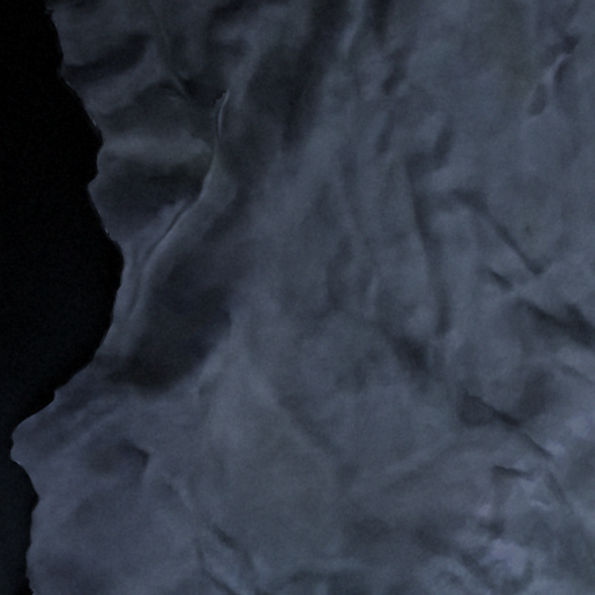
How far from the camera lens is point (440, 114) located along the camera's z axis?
0.834ft

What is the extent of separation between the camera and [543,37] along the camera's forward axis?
0.873 ft

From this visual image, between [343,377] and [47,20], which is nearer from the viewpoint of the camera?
[47,20]

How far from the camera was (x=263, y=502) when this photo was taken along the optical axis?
9.22 inches

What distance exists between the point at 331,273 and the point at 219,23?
0.070 meters

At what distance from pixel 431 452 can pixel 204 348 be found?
0.264ft

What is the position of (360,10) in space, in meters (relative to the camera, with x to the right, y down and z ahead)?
(0.016, -0.074, 0.237)

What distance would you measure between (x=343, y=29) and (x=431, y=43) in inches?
1.16

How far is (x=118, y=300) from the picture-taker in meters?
0.218

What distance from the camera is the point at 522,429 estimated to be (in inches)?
10.60

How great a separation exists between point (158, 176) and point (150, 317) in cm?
3.5

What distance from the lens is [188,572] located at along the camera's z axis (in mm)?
227

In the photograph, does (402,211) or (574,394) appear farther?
(574,394)

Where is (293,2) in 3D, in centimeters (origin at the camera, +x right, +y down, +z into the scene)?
(-0.1, -7.5, 23.2)

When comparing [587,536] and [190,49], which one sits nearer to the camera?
[190,49]

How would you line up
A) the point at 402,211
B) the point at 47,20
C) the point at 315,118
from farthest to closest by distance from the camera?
1. the point at 402,211
2. the point at 315,118
3. the point at 47,20

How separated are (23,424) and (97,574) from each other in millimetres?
41

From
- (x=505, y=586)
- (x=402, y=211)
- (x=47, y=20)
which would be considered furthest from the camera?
(x=505, y=586)

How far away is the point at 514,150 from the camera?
266 mm

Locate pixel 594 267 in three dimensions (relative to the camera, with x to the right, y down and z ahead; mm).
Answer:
(91, -9, 281)

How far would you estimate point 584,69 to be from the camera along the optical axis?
0.902 feet

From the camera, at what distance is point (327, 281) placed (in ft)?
0.798

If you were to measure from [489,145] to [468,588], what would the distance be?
130 mm
